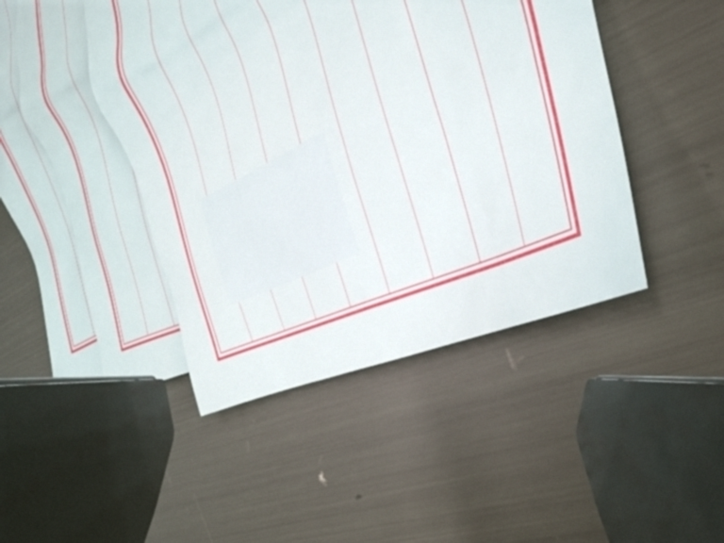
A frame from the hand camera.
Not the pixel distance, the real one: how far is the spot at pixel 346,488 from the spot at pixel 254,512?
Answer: Straight line: 4.8 cm.
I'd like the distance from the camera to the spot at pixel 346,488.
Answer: Its depth is about 26.9 cm.
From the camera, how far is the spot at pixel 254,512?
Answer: 29.7 cm or so.
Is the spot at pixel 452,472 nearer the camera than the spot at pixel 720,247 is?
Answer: No.
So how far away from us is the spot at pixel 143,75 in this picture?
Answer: It's about 28.7 cm away.
